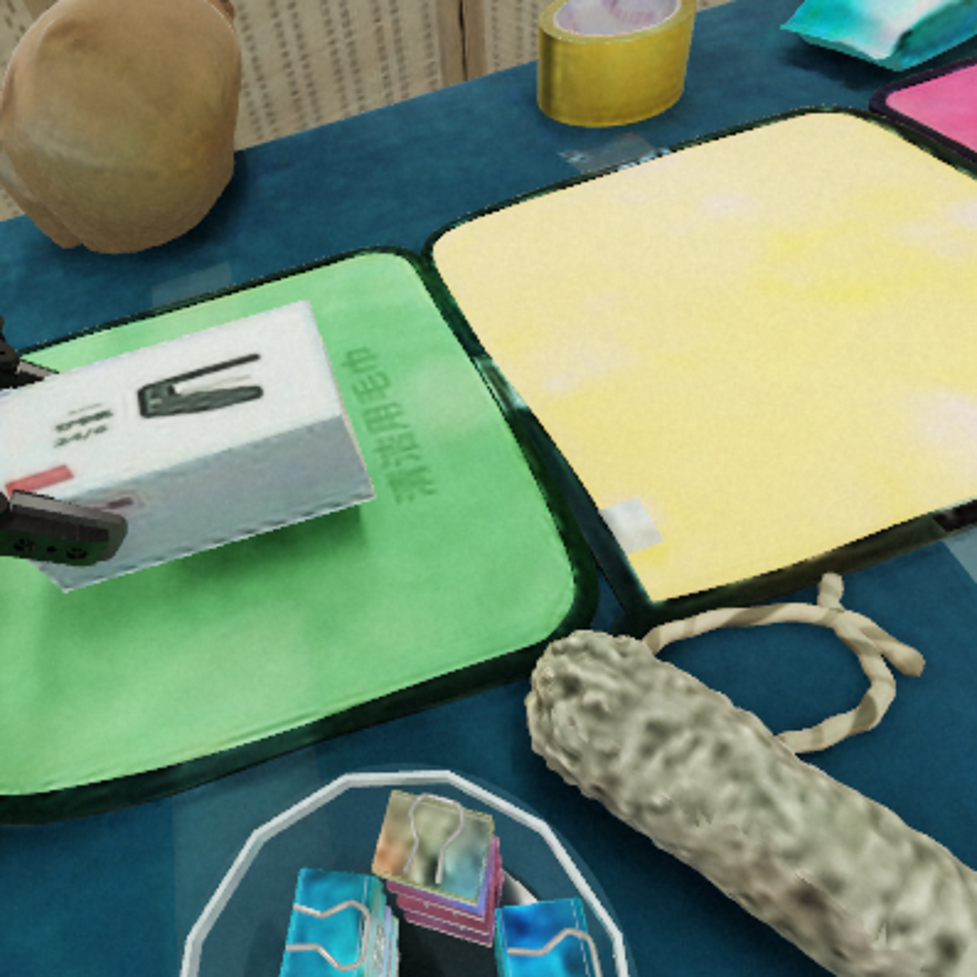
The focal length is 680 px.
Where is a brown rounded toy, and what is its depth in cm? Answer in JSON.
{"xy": [124, 102], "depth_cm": 36.4}
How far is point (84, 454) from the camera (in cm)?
23.5
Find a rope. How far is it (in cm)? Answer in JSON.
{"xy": [914, 901], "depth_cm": 15.4}
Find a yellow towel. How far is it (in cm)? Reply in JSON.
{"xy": [764, 377], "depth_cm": 30.7}
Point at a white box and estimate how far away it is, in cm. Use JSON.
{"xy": [207, 397], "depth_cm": 24.2}
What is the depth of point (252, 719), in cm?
25.0
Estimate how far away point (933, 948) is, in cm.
15.2
